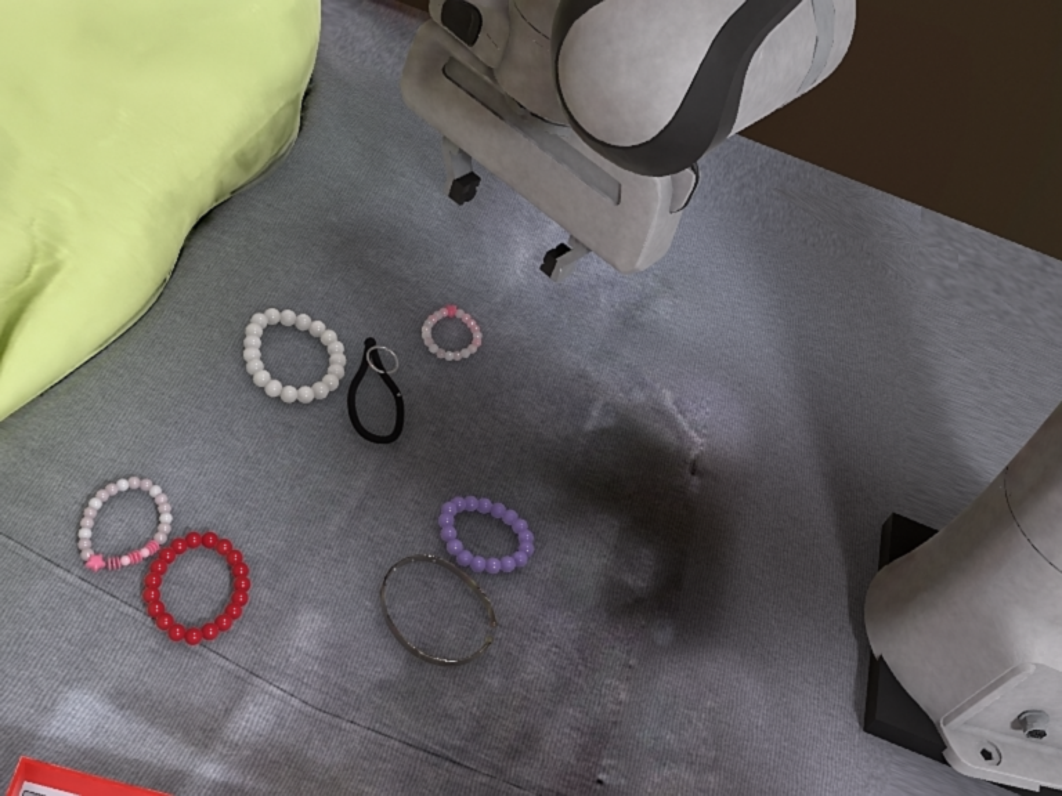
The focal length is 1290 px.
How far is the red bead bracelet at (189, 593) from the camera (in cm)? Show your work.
Real span ≈ 6.2 cm
Endpoints: (157, 626), (234, 550)
Span in the image = sqrt((234 - 157)^2 + (626 - 550)^2) = 108 px
Depth = focal length * real span / span in the image = 1290 * 6.2 / 108 = 74.1 cm
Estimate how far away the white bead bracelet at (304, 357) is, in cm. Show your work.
Real span ≈ 6.6 cm
Endpoints: (243, 352), (345, 361)
Span in the image = sqrt((345 - 243)^2 + (361 - 352)^2) = 102 px
Depth = focal length * real span / span in the image = 1290 * 6.6 / 102 = 83.5 cm
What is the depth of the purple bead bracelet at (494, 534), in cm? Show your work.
Real span ≈ 5.7 cm
Endpoints: (441, 534), (532, 534)
Span in the image = 532 - 441 = 91 px
Depth = focal length * real span / span in the image = 1290 * 5.7 / 91 = 80.8 cm
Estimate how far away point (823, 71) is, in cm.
66.3
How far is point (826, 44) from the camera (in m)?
0.644
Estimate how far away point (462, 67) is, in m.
0.785
